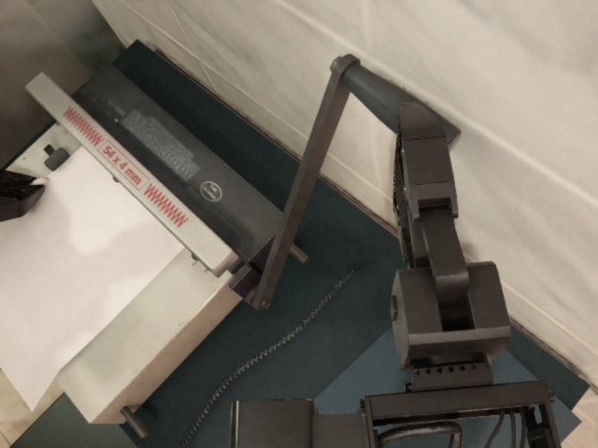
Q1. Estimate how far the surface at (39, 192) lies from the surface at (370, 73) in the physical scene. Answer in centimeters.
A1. 49.0

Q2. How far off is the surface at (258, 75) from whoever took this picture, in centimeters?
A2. 64.0

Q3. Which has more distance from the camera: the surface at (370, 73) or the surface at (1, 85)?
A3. surface at (1, 85)

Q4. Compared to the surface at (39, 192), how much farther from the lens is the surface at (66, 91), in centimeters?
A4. 38.7

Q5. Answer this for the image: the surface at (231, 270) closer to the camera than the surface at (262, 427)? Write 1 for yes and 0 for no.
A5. 0

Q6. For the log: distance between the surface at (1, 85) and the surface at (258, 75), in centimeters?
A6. 58.7

